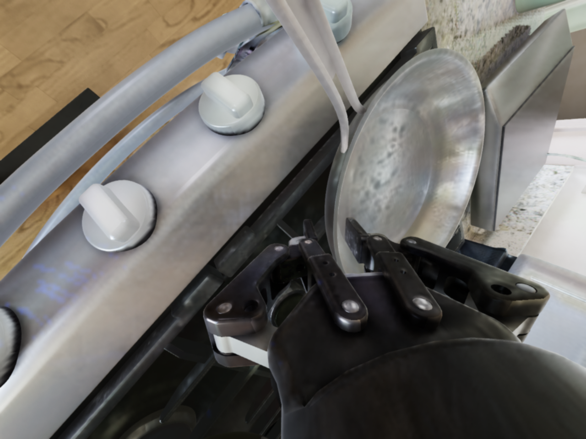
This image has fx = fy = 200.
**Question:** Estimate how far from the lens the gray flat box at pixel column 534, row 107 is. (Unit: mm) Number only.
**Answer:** 384

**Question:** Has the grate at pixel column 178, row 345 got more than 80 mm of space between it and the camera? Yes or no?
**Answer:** yes

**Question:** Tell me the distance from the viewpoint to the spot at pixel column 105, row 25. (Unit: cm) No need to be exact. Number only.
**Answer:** 71

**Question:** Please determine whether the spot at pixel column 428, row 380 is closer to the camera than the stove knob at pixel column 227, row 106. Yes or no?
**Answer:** yes

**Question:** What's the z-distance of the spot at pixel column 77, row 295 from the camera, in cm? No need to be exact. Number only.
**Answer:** 14

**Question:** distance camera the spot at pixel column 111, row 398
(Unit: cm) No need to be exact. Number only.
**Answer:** 17

